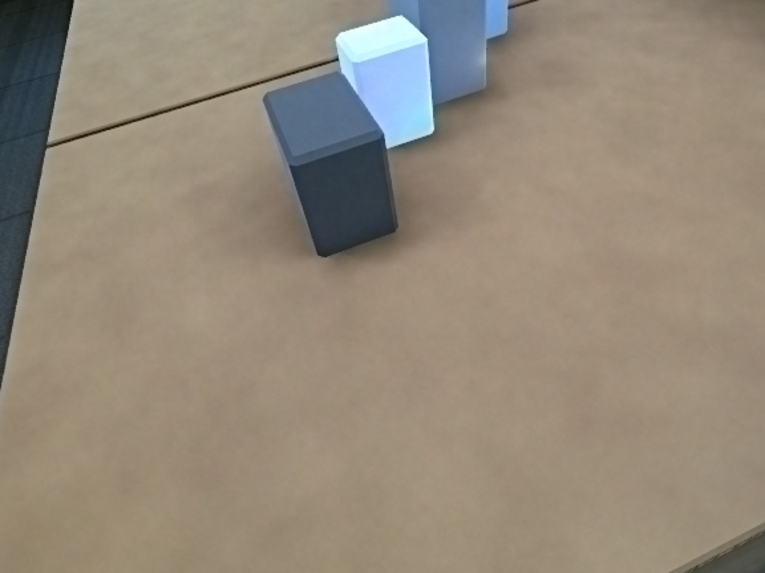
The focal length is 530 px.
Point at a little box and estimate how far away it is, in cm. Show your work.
Position in the image: (359, 199)
Edge pixels: (310, 79), (364, 242)
Size in pixels = √((364 − 310)² + (242 − 79)²) = 172 px
Physical size ≈ 5.9 cm
Depth = focal length × physical size ÷ size in pixels = 530 × 5.9 ÷ 172 = 18.2 cm
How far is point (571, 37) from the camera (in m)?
0.27
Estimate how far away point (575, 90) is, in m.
0.23
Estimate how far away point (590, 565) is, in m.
0.11
